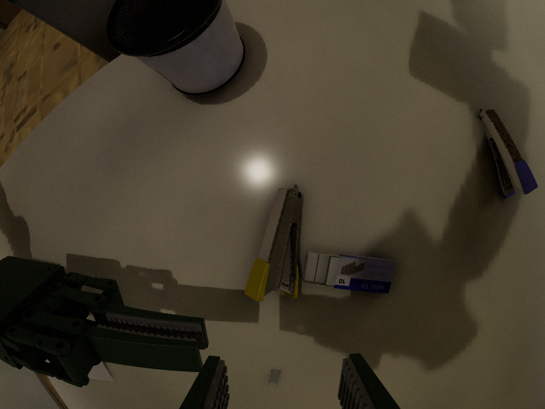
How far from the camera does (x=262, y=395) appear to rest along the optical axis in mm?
234

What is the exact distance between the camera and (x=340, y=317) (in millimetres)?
222

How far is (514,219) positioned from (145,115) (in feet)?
1.334

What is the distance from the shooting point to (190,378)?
0.795 ft

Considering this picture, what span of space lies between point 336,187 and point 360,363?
0.511 ft

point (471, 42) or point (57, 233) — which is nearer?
point (471, 42)

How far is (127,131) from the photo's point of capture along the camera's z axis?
23.7 centimetres

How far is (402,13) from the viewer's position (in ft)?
0.661

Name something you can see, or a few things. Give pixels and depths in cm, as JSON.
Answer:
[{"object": "mesh bin", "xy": [150, 33], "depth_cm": 18.1}, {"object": "yellow-tipped stapler", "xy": [280, 244], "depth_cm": 19.9}, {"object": "purple-tipped stapler", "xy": [501, 144], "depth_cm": 17.8}]

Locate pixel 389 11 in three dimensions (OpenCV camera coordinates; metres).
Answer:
(0.123, -0.202, 0.203)

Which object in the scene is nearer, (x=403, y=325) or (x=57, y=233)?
(x=403, y=325)

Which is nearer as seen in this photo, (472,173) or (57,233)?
(472,173)

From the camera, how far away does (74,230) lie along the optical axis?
0.251 m

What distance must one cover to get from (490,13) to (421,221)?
295mm

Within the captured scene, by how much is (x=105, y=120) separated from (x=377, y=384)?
320 mm

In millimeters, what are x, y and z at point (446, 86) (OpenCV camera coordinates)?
(173, -117, 201)

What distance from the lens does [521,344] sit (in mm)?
197

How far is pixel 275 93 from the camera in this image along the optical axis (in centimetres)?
22.0
